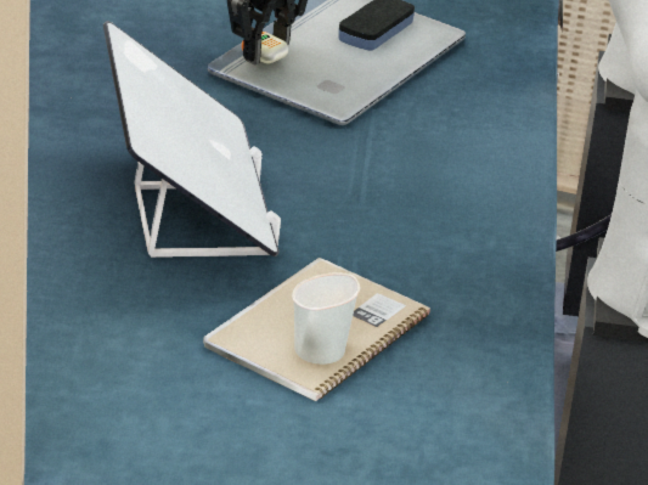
est. length of the white container (m): 0.1
